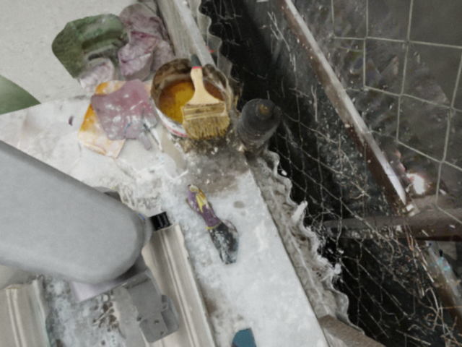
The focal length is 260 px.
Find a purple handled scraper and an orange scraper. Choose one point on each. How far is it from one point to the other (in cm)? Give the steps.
Purple handled scraper: pixel (222, 241), depth ≈ 50.1 cm
Orange scraper: pixel (90, 139), depth ≈ 51.9 cm
Gap across the image ≈ 33.7 cm
Depth gap = 51.9 − 50.1 = 1.8 cm
Distance = √(gap across the image² + depth gap²) = √(33.7² + 1.8²) = 33.7 cm
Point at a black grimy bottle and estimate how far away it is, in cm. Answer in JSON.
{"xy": [250, 126], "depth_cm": 47.4}
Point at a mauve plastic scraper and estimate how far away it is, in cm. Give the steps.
Location: (123, 113)
Edge pixels: (103, 129), (152, 109)
Apparent size = √((152 − 103)² + (129 − 109)²) = 53 px
Real size ≈ 10.7 cm
Depth = focal length × real size ÷ apparent size = 260 × 10.7 ÷ 53 = 52.5 cm
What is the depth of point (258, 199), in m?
0.553
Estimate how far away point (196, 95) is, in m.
0.506
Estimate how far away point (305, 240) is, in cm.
60.6
